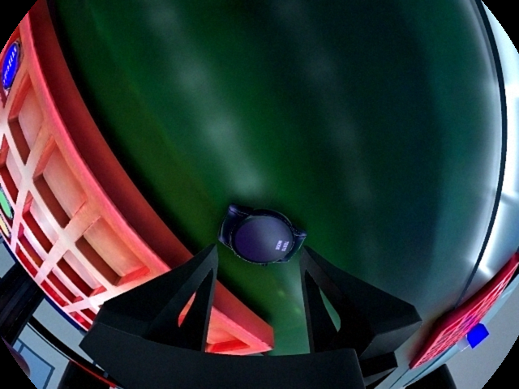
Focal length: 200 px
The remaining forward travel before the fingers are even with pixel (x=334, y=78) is 0.022 metres.
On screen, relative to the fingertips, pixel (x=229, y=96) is higher.
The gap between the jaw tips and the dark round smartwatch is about 0.014 metres.
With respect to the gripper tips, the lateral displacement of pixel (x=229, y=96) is 0.016 metres left.
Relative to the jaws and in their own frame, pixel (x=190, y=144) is 0.040 metres left, 0.060 metres up and 0.022 metres forward.
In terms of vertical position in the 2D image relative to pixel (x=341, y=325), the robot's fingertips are further up.
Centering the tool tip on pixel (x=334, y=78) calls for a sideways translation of 0.041 metres right.
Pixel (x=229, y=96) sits 0.100 metres from the camera.
